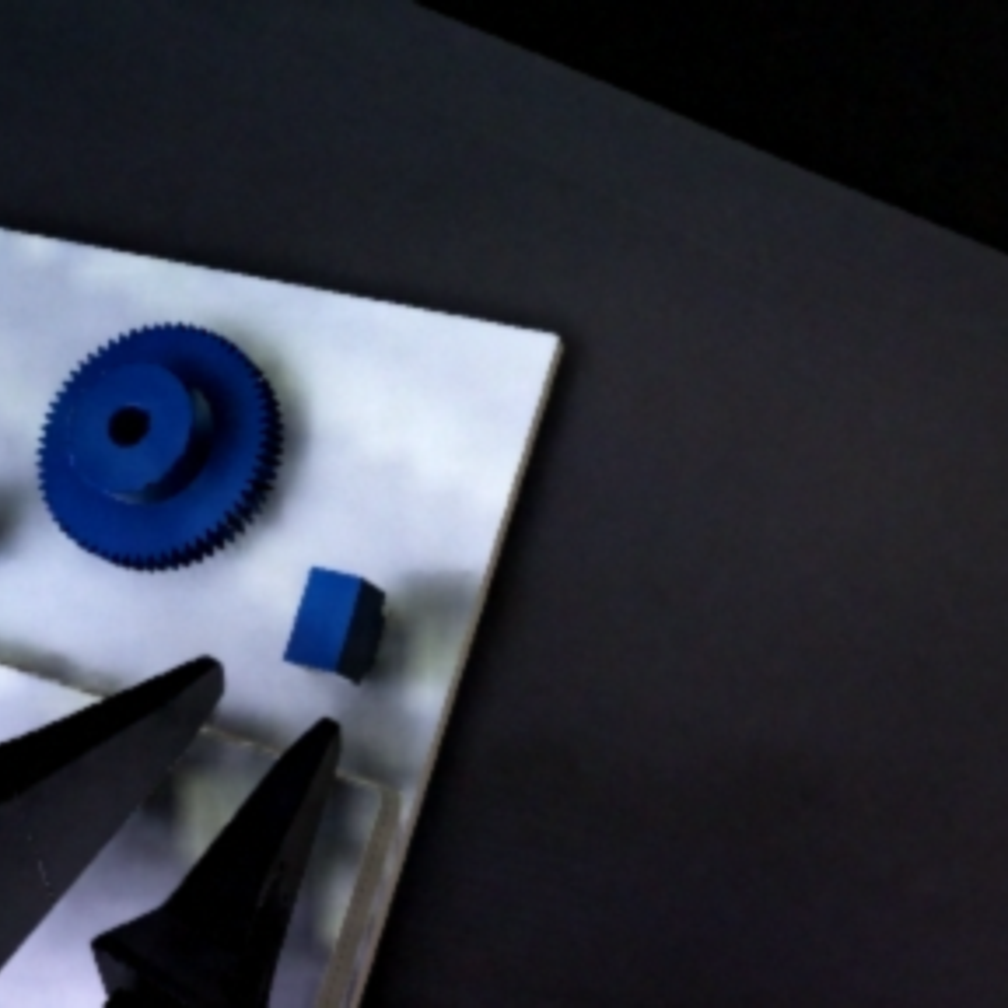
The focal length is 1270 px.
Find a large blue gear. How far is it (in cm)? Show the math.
Location: (201, 442)
Edges: (52, 520), (265, 378)
Size in the image = sqrt((265 - 52)**2 + (520 - 378)**2) = 256 px
True size ~ 6.3 cm
Depth = focal length * true size / size in the image = 1270 * 6.3 / 256 = 31.3 cm
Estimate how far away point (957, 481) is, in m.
0.275
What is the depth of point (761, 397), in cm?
29.1
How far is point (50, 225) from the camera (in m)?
0.358
